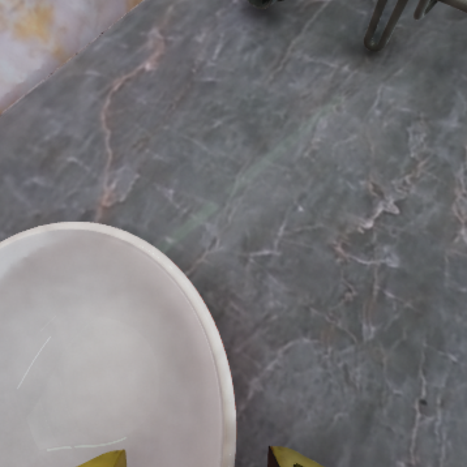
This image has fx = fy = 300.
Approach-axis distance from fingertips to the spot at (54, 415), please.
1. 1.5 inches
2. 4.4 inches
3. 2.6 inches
1. 1.5 inches
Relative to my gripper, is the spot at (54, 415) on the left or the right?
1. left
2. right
1. left
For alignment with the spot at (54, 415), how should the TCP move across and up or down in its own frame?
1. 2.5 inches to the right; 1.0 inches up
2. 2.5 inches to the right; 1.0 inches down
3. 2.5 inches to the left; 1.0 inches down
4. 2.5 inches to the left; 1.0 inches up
3. 2.5 inches to the left; 1.0 inches down
